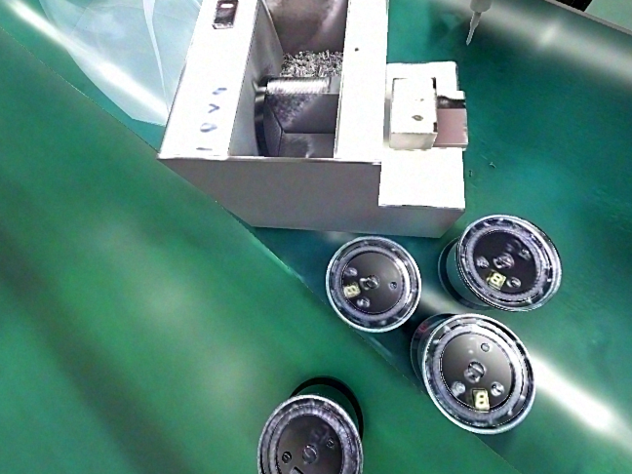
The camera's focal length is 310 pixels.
Give your best guess for how wide the dark housing seen at x=371, y=292 is. Use a full sentence.
Answer: A gripper closing on the dark housing seen at x=371, y=292 needs an opening of about 3 inches.
Depth reading at the white box seen at x=396, y=174? Use a full sentence.
Answer: From the viewpoint of this photo, the white box seen at x=396, y=174 is 9 inches away.
distance camera the dark housing seen at x=371, y=292
Use a full sentence.
Answer: The depth of the dark housing seen at x=371, y=292 is 9 inches.
